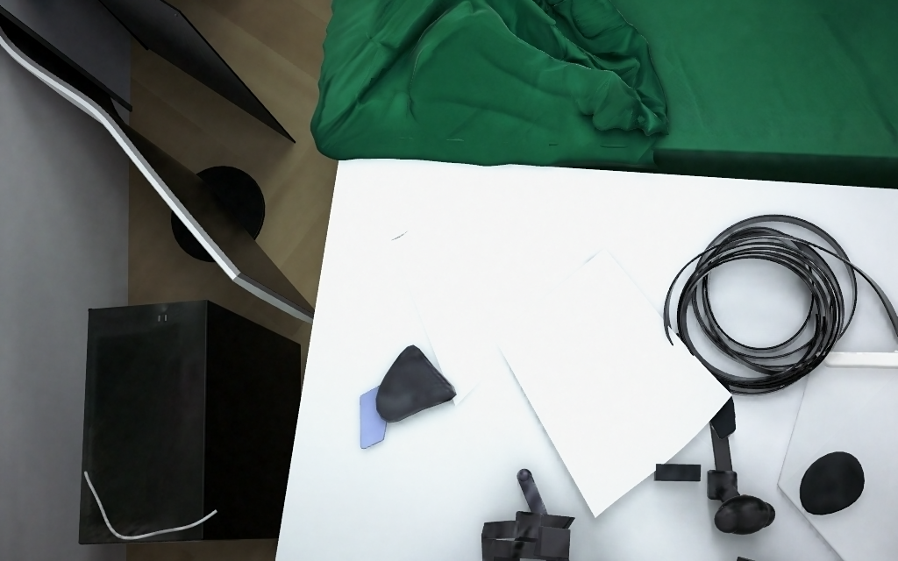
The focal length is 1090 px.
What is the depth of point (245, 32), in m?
2.49
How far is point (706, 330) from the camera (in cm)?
140.2
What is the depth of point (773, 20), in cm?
147.2
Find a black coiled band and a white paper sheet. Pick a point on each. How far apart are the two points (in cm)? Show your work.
Black coiled band: at (690, 287), depth ≈ 137.6 cm
White paper sheet: at (623, 354), depth ≈ 142.0 cm
Offset across the image ≈ 11.7 cm
Depth offset = 142.0 − 137.6 = 4.4 cm
Distance = √(offset across the image² + depth offset²) = √(11.7² + 4.4²) = 12.5 cm
